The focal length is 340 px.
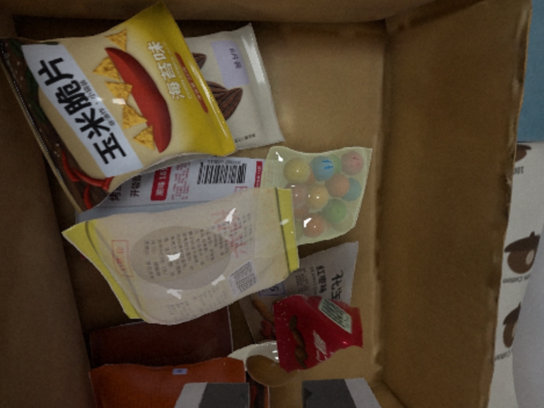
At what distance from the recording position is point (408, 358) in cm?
30.3

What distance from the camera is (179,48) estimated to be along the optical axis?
0.178 metres

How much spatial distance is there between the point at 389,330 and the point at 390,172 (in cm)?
15.3

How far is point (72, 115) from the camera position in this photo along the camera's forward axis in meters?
0.145

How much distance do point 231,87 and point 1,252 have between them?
0.137m

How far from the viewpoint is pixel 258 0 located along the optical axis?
0.184 m

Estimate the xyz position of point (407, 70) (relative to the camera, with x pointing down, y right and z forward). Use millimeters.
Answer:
(-101, 102, 248)

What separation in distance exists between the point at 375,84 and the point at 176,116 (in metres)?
0.171

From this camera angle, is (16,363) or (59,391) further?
(59,391)

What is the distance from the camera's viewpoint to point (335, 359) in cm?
31.5

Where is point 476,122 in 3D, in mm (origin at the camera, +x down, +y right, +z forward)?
(-51, 125, 203)

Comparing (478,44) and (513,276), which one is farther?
(513,276)

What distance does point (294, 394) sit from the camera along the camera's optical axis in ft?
1.000

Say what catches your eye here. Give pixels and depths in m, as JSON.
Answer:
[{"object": "vacuum packed brown egg", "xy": [253, 355], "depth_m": 0.258}, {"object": "red triangular snack pack", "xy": [317, 318], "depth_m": 0.228}, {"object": "yellow edged snack bag", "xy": [218, 250], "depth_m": 0.199}]

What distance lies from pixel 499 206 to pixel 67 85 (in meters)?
0.234

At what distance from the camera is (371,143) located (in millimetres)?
275

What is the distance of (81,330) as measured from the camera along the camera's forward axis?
22.6cm

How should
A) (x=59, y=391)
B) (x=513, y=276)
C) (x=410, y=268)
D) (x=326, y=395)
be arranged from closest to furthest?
(x=326, y=395), (x=59, y=391), (x=410, y=268), (x=513, y=276)
